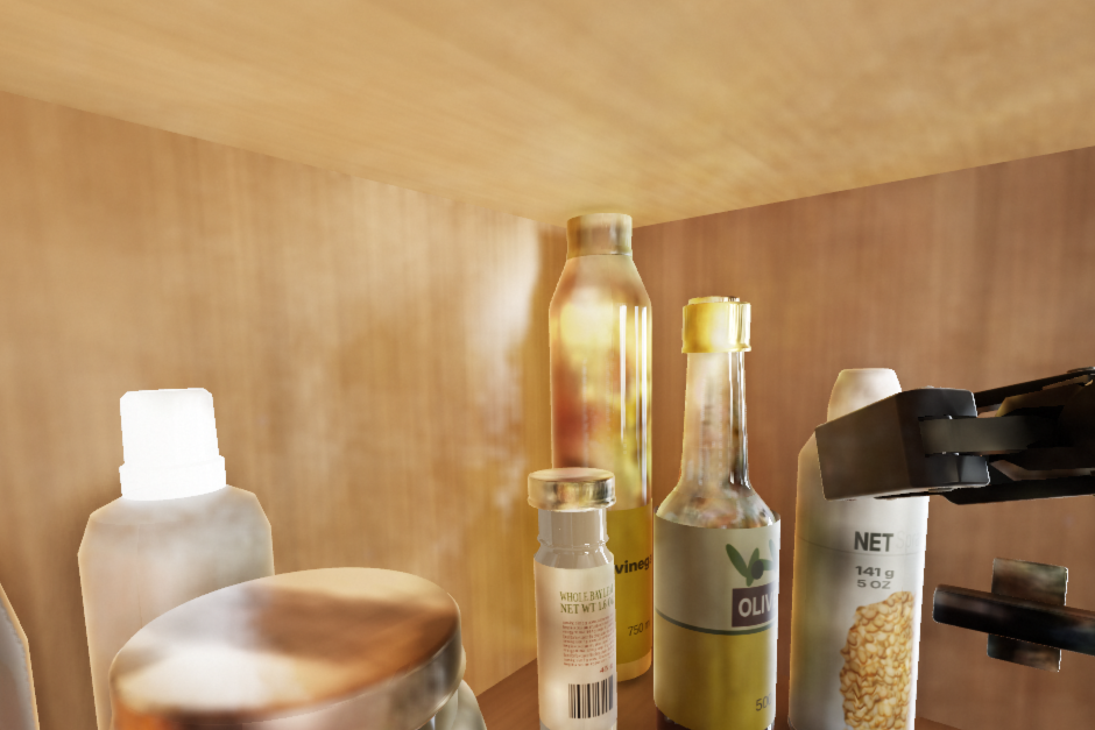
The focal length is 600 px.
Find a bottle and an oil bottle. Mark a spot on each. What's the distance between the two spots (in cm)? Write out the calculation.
Bottle: at (862, 560), depth ≈ 27.8 cm
Oil bottle: at (730, 692), depth ≈ 27.9 cm
Gap across the image ≈ 8.6 cm
Depth gap = 27.9 - 27.8 = 0.1 cm
Total distance = √(gap across the image² + depth gap²) = √(8.6² + 0.1²) = 8.6 cm
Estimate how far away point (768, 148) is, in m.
0.254
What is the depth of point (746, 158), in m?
0.267
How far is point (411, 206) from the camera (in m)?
0.302
